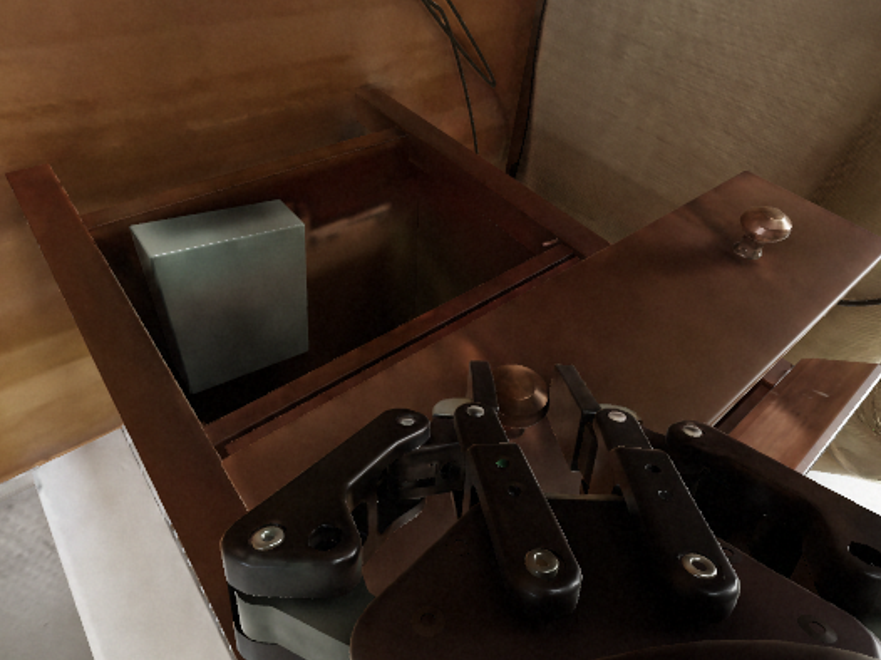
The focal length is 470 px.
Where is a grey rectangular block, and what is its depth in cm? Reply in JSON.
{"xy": [213, 260], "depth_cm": 48.0}
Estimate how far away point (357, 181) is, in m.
0.606
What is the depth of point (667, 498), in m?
0.093
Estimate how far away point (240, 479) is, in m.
0.157
